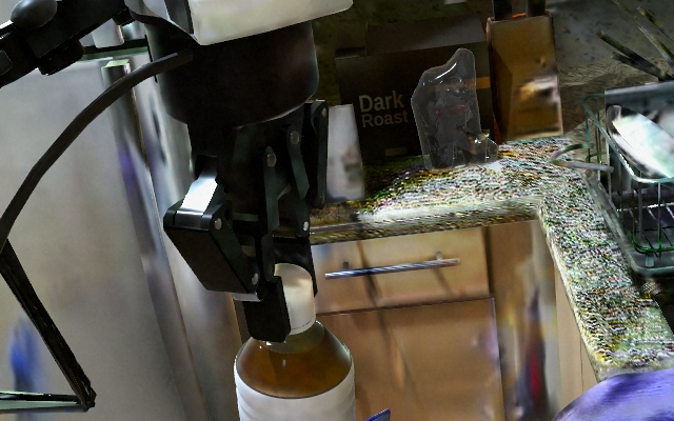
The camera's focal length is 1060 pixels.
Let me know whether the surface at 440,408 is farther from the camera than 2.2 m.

No

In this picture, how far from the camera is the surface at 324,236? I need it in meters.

1.56 m

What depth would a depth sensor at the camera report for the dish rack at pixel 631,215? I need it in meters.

1.39 m

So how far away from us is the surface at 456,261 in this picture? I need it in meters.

1.57 m

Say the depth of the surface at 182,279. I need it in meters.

1.49 m

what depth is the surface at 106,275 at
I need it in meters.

1.49 m

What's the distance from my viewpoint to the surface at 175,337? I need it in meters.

1.47 m

